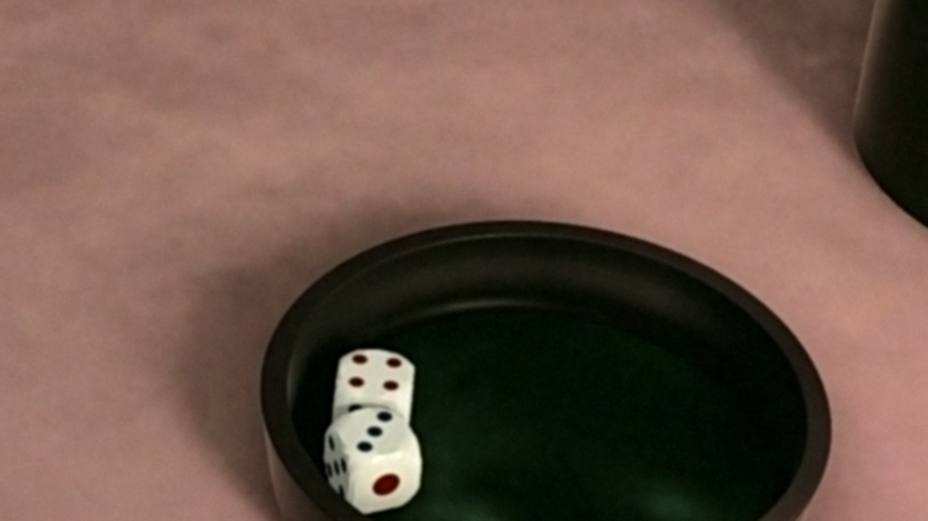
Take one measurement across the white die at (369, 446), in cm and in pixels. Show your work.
True size ≈ 1.5 cm
Opposite edges: (362, 408), (382, 510)
Apparent size = sqrt((382 - 362)^2 + (510 - 408)^2) = 104 px
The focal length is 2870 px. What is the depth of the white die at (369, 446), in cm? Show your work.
Distance from the camera = focal length * true size / apparent size = 2870 * 1.5 / 104 = 41.4 cm
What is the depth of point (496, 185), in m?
0.482
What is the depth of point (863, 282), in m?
0.474
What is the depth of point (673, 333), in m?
0.450
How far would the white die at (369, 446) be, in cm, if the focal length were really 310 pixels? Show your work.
Distance from the camera = focal length * true size / apparent size = 310 * 1.5 / 104 = 4.5 cm
